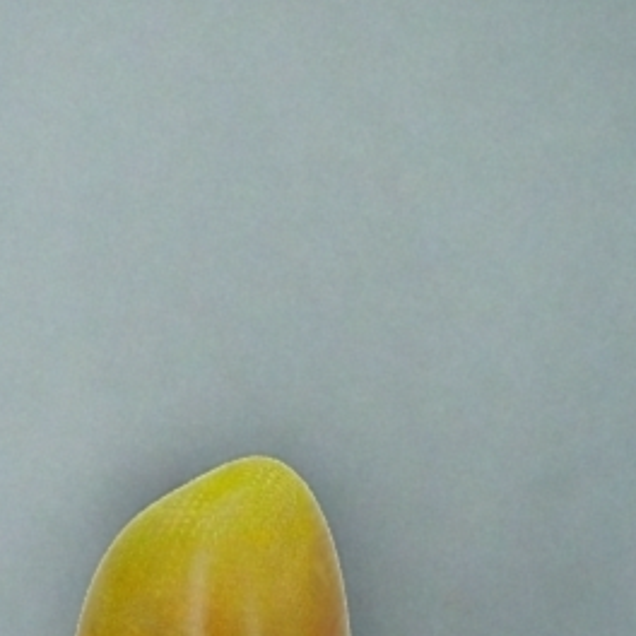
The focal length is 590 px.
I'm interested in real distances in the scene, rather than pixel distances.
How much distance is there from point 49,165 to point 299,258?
53 millimetres

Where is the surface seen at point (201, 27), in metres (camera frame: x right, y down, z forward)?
(-0.022, -0.063, 0.115)

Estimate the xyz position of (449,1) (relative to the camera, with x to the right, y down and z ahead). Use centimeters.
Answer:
(3.3, -7.5, 12.6)

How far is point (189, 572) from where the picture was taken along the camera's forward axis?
6.4 centimetres

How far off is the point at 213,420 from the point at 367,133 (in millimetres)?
64

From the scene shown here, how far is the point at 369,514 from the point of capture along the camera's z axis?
0.106 m

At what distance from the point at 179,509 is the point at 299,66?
0.299 feet

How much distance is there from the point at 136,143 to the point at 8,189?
27 mm

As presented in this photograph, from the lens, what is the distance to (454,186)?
0.388ft

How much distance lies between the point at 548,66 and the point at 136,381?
11.7cm

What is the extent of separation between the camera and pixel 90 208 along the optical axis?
0.106m

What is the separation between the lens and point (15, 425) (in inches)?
3.85

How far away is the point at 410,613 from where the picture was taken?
4.13 inches

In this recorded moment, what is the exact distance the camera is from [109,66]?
11.1cm

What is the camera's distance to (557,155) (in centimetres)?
12.4

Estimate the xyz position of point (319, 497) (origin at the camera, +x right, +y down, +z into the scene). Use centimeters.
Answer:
(0.1, 3.3, 10.5)

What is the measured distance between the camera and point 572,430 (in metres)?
0.116

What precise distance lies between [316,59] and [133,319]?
2.60 inches
